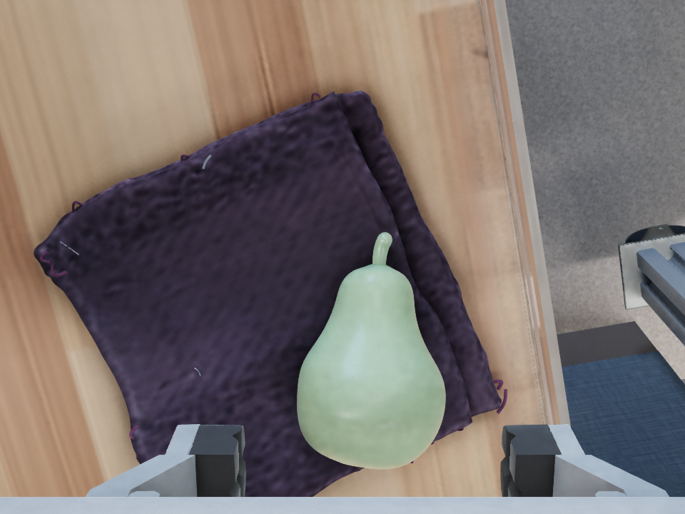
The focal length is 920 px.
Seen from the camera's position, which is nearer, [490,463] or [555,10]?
[490,463]

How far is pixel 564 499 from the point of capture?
15.7 cm

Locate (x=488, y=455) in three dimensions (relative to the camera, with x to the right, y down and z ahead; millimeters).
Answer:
(45, 61, 281)

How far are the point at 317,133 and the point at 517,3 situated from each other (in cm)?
54.5

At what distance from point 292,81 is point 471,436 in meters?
0.119

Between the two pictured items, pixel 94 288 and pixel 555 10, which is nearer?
pixel 94 288

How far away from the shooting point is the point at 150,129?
25.6 centimetres

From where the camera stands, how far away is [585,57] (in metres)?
0.748

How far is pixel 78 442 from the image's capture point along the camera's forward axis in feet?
0.931

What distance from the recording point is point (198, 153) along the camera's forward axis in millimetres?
247

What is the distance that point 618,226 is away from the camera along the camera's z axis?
0.787 meters

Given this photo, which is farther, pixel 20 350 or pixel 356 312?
pixel 20 350

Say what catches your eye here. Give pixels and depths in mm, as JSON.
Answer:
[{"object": "pear", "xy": [384, 371], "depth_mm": 223}]

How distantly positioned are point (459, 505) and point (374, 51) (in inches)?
5.35

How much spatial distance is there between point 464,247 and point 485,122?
3.6 centimetres

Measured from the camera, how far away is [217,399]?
0.857ft

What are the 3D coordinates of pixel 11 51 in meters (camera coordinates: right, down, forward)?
(-0.090, -0.056, 0.251)

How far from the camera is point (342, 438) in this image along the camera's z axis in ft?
0.728
